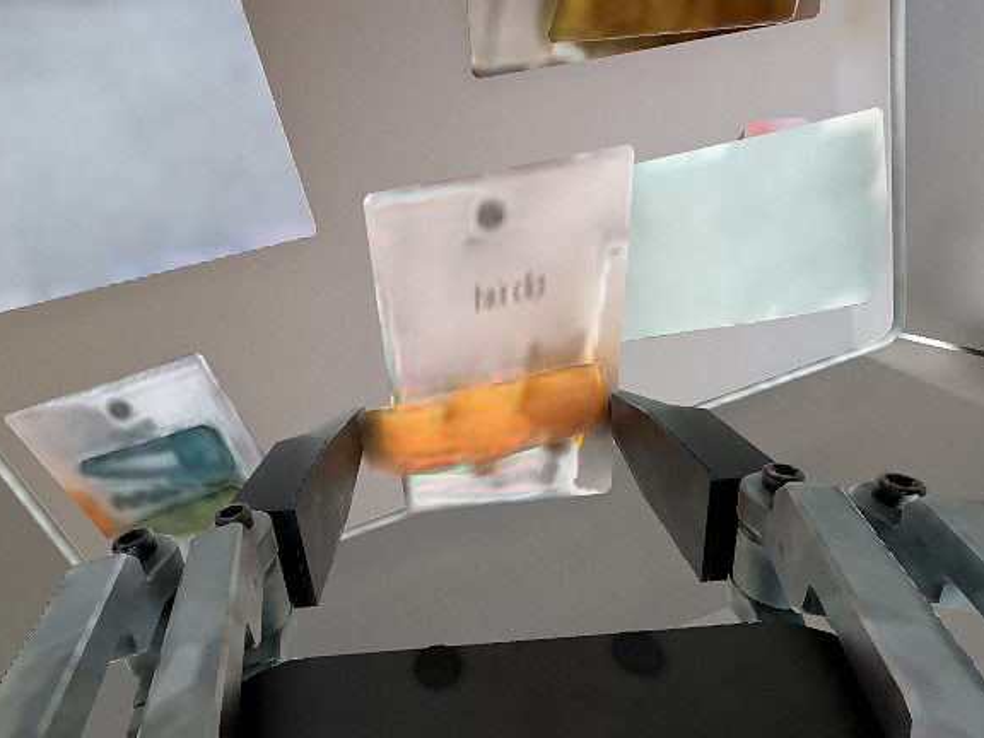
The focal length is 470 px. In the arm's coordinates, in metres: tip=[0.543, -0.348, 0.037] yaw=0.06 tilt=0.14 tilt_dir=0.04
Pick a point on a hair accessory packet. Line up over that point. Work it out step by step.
Hair accessory packet: at (815, 214)
Spot straight below the gripper: (468, 378)
Offset right in the image ~ 0.113 m
Offset up in the image ~ 0.042 m
Image right, in the arm's axes = (cos(yaw), sin(yaw)) = (cos(0.06), sin(0.06)) = (0.998, 0.060)
Image up, in the arm's axes = (-sin(yaw), cos(yaw)) = (-0.060, 0.998)
Move = offset right * image right + offset up * image up = 0.113 * (0.998, 0.060) + 0.042 * (-0.060, 0.998) = (0.110, 0.049) m
New position = tip + move = (0.543, -0.348) + (0.110, 0.049) = (0.653, -0.299) m
Distance to move = sqrt(0.110**2 + 0.049**2) = 0.120 m
Lined up before the move (within 0.02 m)? 0.120 >= 0.02, so no
